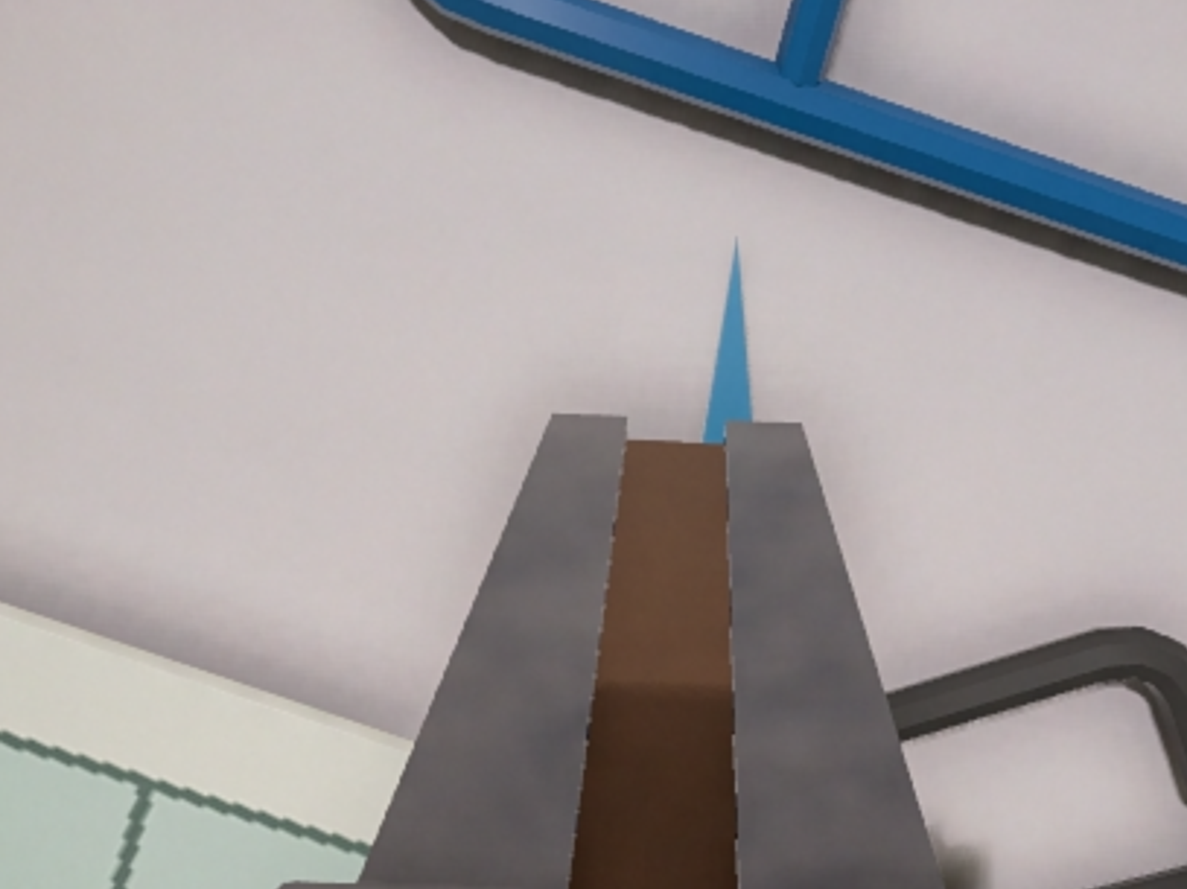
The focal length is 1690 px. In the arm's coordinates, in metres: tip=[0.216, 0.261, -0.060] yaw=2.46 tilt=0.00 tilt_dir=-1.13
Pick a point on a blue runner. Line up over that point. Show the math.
Blue runner: pixel (823, 103)
Where the gripper would land: (677, 461)
Error right in the image ≈ 0.007 m
Error up in the image ≈ 0.021 m
Image right, in the arm's axes = (cos(yaw), sin(yaw)) = (cos(2.46), sin(2.46)) = (-0.777, 0.630)
Image up, in the arm's axes = (-sin(yaw), cos(yaw)) = (-0.630, -0.777)
Move = error right · image right + error up · image up = 0.007 · (-0.777, 0.630) + 0.021 · (-0.630, -0.777) = (-0.019, -0.012) m
New position = tip + move = (0.216, 0.261) + (-0.019, -0.012) = (0.197, 0.249) m
Length of the move = √((-0.019)² + (-0.012)²) = 0.022 m
Lined up already (within 0.02 m)? 0.022 ≥ 0.02, so no
